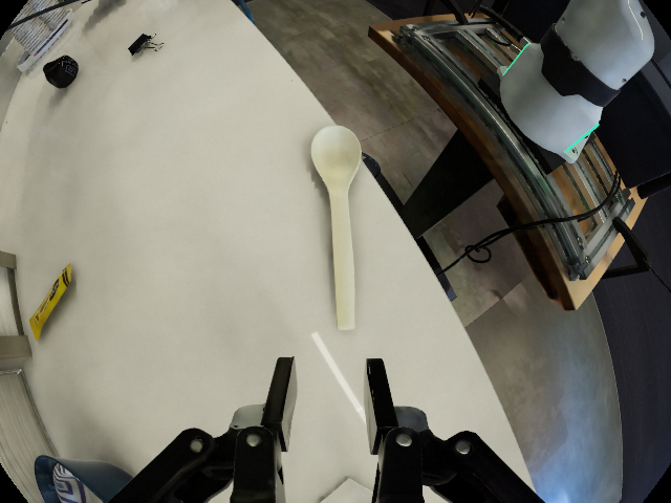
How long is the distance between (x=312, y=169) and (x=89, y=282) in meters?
0.23

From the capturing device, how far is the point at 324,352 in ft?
0.57

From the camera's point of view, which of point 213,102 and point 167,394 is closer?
point 167,394

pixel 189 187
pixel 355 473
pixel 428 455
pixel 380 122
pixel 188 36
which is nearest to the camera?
pixel 428 455

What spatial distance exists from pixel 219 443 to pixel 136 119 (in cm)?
29.8

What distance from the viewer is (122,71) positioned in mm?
227

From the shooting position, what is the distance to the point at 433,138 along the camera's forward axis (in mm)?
1165

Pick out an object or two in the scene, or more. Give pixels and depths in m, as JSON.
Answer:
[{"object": "cream spoon", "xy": [339, 152], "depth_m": 0.196}, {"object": "yellow condiment packet", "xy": [52, 293], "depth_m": 0.163}, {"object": "blue bowl", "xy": [121, 475], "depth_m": 0.130}]

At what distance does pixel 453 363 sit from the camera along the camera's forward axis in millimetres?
173

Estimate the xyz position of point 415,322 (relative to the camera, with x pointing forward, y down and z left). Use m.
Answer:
(0.178, 0.049, -0.055)

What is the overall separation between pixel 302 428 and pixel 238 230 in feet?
0.49

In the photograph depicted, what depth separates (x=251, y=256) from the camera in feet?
0.61

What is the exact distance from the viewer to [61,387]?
157mm

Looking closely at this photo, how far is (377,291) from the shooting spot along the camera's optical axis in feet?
0.60

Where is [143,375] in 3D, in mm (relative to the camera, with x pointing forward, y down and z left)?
(166, 100, 155)

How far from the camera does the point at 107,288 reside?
0.18 meters

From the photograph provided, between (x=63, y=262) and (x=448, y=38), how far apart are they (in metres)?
0.67

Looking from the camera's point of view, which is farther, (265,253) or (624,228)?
(624,228)
